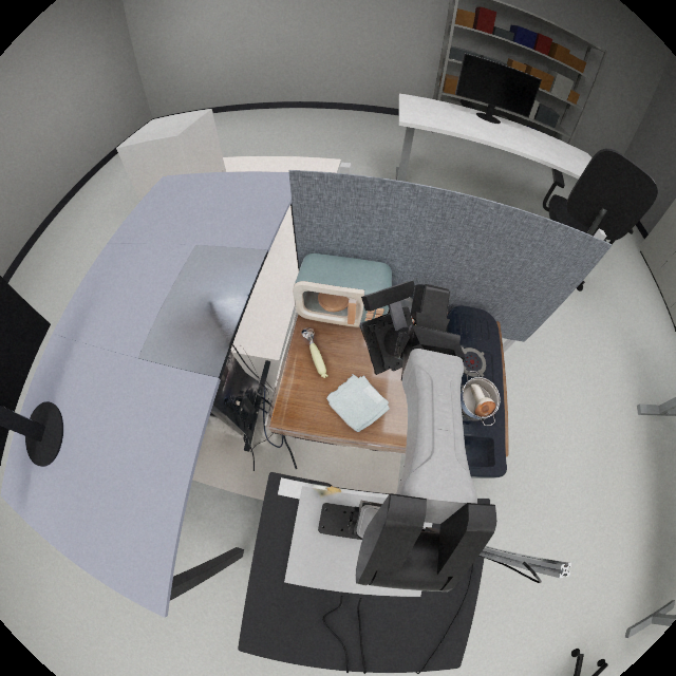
The light blue cloth near 349,402 has a depth from the camera of 0.70 m.
The silver metal pot near 467,399 has a depth from the camera of 0.66 m.
The spot at 436,374 has a depth from the camera of 0.31 m.
